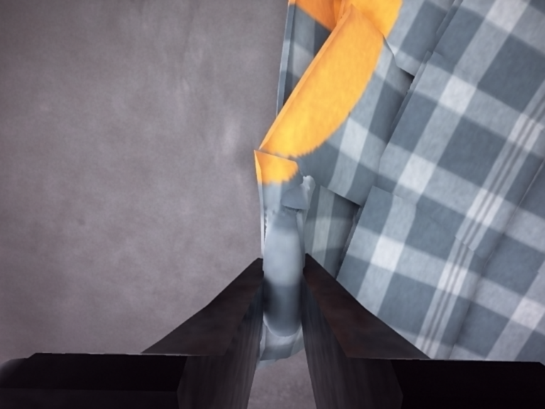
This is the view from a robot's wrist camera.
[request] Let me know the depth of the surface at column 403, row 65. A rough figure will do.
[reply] 7 inches
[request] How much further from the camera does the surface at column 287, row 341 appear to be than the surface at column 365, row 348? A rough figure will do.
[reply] 3 inches
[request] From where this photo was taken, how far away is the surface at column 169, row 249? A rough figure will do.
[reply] 9 inches
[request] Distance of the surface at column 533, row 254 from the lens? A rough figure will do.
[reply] 7 inches
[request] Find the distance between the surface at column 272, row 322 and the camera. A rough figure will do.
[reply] 5 inches
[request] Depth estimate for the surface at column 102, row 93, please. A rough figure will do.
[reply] 8 inches
